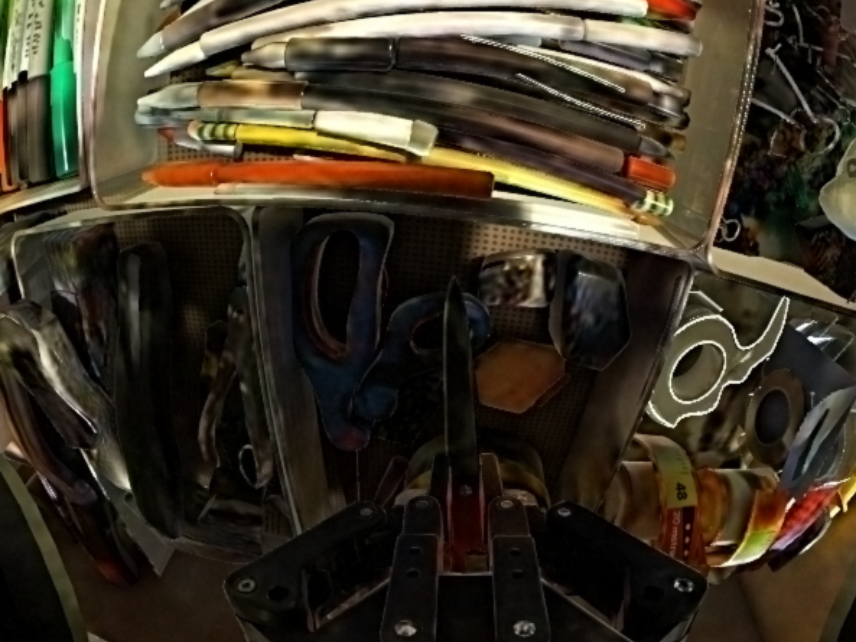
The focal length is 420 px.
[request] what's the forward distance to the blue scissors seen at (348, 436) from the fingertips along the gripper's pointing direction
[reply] around 2cm
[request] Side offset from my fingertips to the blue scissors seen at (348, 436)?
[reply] left 6cm
